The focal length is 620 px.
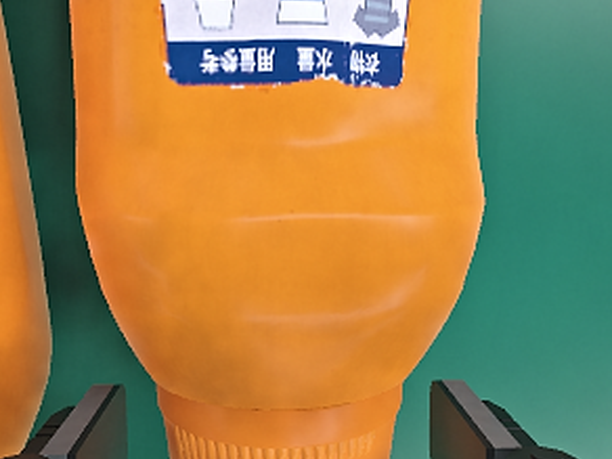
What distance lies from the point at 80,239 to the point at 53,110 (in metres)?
0.037

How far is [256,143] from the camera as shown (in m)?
0.107

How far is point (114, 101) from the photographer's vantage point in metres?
0.110

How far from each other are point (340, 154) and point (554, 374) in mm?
117

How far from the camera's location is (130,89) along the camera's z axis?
10.8 cm

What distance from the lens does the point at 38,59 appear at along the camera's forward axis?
16.5 cm

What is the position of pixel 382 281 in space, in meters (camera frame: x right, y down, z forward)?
(0.013, 0.009, 0.107)

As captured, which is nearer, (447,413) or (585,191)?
(447,413)

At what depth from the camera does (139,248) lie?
4.07 inches

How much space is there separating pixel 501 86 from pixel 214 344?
115 millimetres

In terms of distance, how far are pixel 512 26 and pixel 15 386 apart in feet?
0.509

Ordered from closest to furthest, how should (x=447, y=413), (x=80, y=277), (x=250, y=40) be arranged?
(x=250, y=40), (x=447, y=413), (x=80, y=277)

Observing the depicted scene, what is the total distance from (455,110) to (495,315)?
0.272ft

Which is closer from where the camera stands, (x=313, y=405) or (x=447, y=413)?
(x=313, y=405)

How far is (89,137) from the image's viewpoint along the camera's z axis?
11.5 centimetres

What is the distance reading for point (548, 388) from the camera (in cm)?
18.7

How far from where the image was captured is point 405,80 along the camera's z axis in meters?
0.115

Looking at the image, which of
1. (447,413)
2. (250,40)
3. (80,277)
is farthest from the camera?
(80,277)

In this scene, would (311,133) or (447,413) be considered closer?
(311,133)

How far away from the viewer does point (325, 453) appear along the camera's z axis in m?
0.120

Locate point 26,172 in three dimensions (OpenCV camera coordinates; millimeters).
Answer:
(-66, -13, 144)

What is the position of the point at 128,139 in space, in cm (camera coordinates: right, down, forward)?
(-3.2, -1.6, 10.9)
